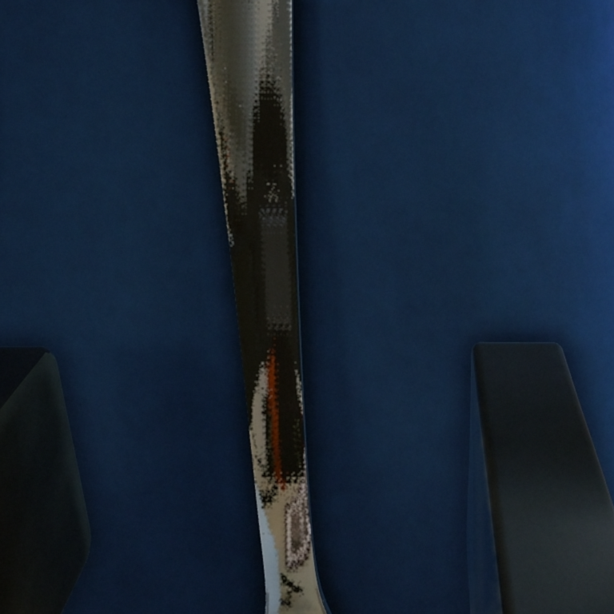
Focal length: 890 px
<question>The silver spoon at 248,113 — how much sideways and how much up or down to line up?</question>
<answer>left by 0.1 in; up by 1.1 in</answer>
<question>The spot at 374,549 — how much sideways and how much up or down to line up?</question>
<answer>right by 0.3 in; down by 0.9 in</answer>
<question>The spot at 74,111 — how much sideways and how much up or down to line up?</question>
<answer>left by 0.7 in; up by 1.0 in</answer>
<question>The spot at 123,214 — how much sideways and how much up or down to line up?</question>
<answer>left by 0.6 in; up by 0.7 in</answer>
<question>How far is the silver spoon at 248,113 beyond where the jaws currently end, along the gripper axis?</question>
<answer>0.3 in</answer>
